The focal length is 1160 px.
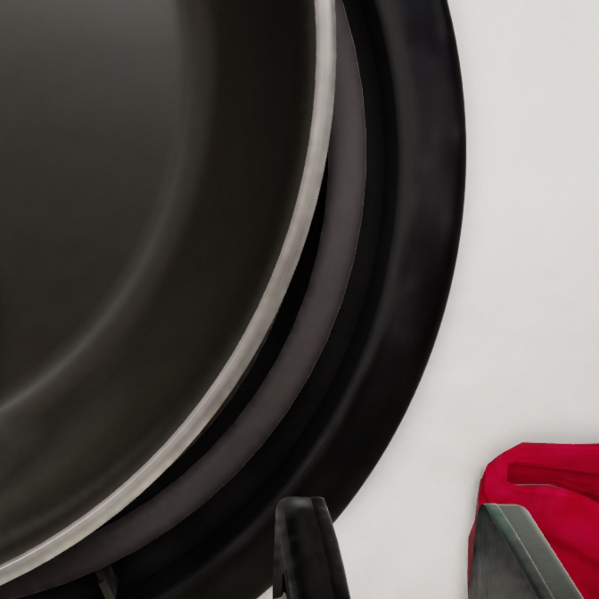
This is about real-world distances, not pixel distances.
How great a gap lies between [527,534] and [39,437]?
11.0cm

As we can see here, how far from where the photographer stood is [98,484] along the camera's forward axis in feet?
0.682

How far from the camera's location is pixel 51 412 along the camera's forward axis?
231 mm

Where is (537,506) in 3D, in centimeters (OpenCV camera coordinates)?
(5.1, 4.5, 25.4)

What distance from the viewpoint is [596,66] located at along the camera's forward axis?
0.251m

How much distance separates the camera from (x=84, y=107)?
8.97 inches

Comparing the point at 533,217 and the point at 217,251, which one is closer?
the point at 217,251

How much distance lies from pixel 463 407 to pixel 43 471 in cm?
9.3

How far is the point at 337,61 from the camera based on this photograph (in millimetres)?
236

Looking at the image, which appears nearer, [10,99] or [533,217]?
[10,99]

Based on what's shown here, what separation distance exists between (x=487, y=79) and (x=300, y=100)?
6.2cm

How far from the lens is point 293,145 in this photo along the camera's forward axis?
0.203 metres

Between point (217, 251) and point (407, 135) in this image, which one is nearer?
point (217, 251)

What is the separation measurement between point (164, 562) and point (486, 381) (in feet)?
0.275

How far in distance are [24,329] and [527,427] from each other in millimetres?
112

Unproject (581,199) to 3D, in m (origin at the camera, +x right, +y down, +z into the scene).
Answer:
(0.060, -0.021, 0.254)

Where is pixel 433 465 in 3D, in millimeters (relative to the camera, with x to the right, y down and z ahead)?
(30, 37, 259)

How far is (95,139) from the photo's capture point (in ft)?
0.751

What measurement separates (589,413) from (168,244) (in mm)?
101

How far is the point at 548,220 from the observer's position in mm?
254

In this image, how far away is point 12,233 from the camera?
0.753 ft
